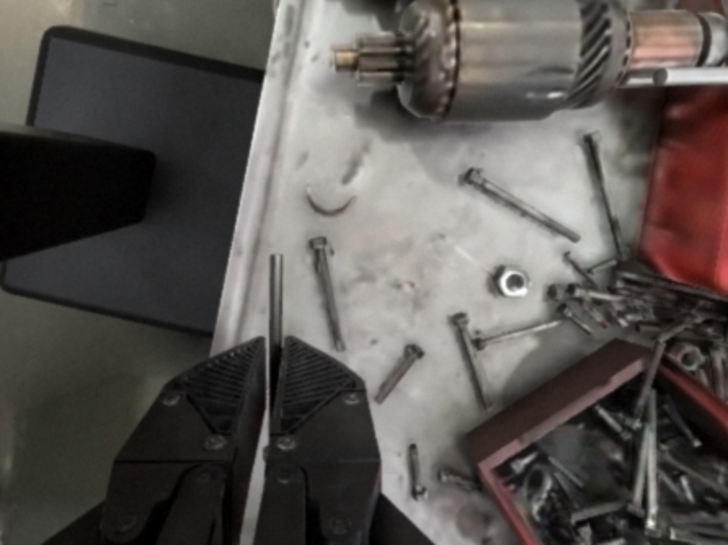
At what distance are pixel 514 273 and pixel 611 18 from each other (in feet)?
0.39

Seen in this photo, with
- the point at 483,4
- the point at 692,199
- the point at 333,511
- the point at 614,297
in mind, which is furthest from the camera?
the point at 614,297

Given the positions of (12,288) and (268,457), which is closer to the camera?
(268,457)

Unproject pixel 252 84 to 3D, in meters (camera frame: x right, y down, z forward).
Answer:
(-0.227, -0.377, 0.770)

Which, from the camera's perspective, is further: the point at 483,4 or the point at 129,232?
the point at 129,232

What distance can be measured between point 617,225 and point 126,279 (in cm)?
85.8

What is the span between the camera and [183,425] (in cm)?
10.5

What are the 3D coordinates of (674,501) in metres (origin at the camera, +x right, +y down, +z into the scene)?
(0.130, 0.093, 0.227)

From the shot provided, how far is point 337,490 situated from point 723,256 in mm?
195

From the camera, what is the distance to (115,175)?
2.058 feet

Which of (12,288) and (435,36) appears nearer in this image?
(435,36)

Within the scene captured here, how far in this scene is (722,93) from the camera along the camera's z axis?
0.646 ft

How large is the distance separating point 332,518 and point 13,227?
1.730ft

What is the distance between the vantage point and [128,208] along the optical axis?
714mm

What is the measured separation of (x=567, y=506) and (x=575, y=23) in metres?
0.22

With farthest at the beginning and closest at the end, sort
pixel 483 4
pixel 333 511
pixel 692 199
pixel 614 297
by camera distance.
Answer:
pixel 614 297 → pixel 692 199 → pixel 483 4 → pixel 333 511

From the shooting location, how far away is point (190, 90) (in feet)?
2.48

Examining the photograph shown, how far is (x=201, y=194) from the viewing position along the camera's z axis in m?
0.81

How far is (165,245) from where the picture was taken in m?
0.82

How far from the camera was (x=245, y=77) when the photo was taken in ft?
2.52

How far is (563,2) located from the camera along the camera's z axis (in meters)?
0.16

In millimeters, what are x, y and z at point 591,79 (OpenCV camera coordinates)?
(89, -80, 173)

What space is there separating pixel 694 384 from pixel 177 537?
217mm
